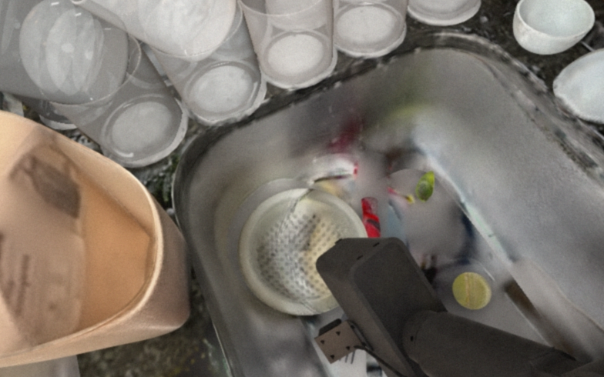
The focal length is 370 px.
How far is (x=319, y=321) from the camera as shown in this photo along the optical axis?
16.87 inches

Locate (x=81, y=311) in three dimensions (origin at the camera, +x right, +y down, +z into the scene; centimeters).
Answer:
(-11.8, 6.6, 19.8)

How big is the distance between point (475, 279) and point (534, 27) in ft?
0.90

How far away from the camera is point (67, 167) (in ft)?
0.71

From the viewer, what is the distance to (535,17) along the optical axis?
0.35m

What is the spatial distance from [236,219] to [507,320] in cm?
34.1

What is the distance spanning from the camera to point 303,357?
0.41 metres

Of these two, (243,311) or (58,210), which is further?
(243,311)

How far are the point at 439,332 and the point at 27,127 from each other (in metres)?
0.25

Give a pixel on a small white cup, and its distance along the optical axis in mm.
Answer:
(541, 11), 350 mm

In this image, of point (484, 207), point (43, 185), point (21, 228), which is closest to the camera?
point (21, 228)

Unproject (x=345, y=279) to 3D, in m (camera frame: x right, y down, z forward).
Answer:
(0.030, 0.062, 0.248)

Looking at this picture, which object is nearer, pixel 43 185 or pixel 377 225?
pixel 43 185

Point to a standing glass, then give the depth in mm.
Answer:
(154, 113), 305 mm

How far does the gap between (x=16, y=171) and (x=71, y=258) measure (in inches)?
2.10

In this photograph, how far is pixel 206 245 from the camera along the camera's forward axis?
0.38m

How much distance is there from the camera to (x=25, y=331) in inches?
6.24

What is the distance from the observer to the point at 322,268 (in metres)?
0.30

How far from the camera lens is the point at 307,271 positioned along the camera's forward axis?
0.45 meters
